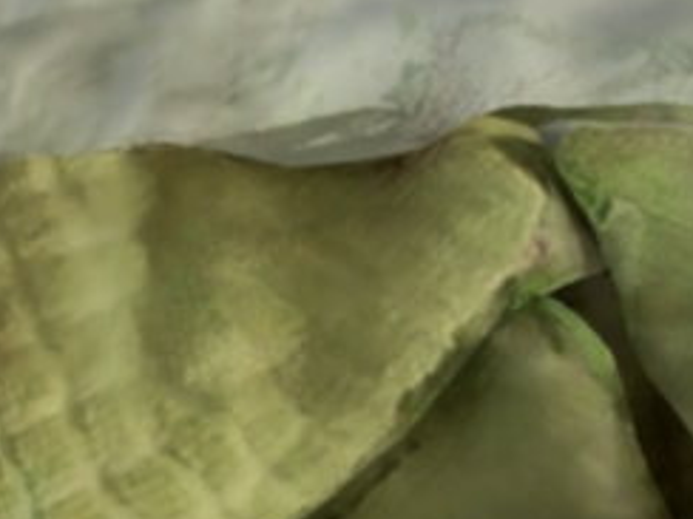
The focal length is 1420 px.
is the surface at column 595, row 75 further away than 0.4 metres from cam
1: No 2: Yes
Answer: 1: No
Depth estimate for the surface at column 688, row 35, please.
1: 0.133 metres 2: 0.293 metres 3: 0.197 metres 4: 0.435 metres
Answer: 3: 0.197 metres
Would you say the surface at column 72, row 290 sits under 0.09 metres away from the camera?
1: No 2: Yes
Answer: 1: No
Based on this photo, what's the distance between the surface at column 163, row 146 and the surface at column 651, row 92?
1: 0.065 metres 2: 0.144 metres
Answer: 1: 0.065 metres
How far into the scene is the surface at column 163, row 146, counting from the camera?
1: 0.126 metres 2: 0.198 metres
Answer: 2: 0.198 metres
